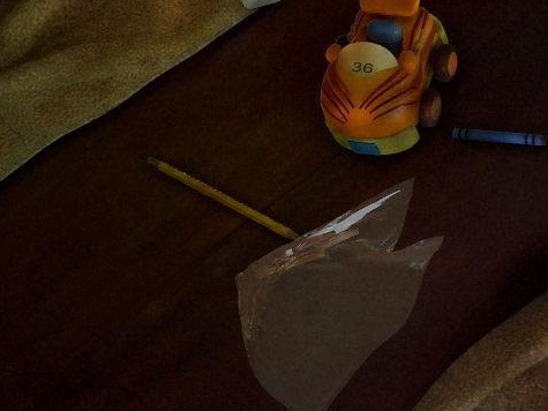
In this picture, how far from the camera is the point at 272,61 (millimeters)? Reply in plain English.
Roughly 1205 mm.
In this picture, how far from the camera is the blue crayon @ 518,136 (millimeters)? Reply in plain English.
Roughly 1077 mm.
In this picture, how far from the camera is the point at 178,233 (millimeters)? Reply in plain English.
Roughly 1151 mm.
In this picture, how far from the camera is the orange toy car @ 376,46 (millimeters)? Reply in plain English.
Roughly 1086 mm.
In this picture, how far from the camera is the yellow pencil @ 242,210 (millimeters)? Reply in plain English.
Roughly 1132 mm.
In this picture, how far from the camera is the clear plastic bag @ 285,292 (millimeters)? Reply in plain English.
Roughly 1032 mm.
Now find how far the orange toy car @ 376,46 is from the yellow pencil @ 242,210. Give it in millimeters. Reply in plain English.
Around 166 mm, point to point.
